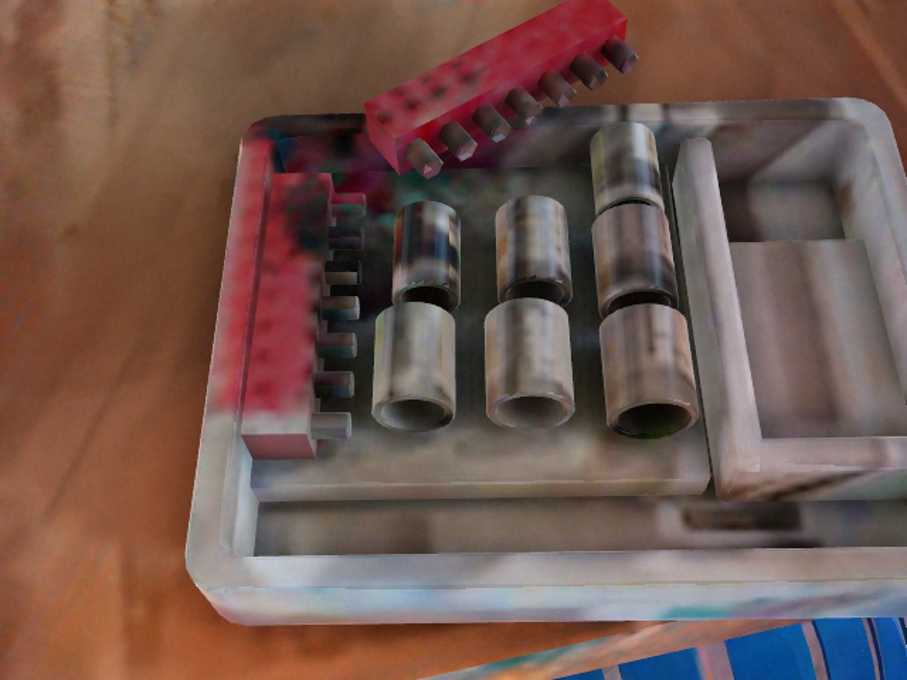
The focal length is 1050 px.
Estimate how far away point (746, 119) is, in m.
0.241
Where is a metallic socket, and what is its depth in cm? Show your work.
Position in the image: (540, 274)
Endpoints: (496, 251), (569, 251)
Apparent size = 569 - 496 = 73 px
Real size ≈ 1.6 cm
Distance from the camera = focal length * real size / apparent size = 1050 * 1.6 / 73 = 23.0 cm
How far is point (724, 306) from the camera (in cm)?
22.0
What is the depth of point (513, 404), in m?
0.216
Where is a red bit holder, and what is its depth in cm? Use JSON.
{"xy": [275, 352], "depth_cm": 21.4}
